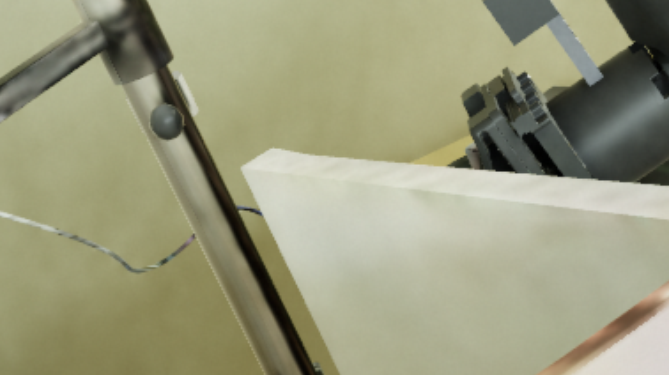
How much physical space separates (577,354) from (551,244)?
234 mm

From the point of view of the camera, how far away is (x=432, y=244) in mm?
652

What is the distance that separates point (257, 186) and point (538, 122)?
0.482 ft

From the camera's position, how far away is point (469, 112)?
2.525 feet

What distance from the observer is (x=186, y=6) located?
7.738 ft

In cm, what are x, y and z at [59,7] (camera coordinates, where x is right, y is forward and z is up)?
(-40.4, 231.3, 26.4)

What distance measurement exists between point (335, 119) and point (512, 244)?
1.86 metres

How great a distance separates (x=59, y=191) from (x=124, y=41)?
126.5cm

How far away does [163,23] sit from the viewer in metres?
2.36

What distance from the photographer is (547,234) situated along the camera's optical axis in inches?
22.63

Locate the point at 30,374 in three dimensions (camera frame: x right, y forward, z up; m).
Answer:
(-0.466, 2.425, -0.288)

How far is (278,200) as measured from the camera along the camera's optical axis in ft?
2.48

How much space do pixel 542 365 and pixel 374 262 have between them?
108mm

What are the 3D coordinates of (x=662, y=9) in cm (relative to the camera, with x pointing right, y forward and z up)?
(14.3, 66.9, 7.8)

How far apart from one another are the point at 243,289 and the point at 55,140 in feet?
3.95

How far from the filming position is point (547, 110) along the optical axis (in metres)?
0.74

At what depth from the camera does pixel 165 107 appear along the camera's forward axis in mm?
1145

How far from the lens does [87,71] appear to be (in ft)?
7.69
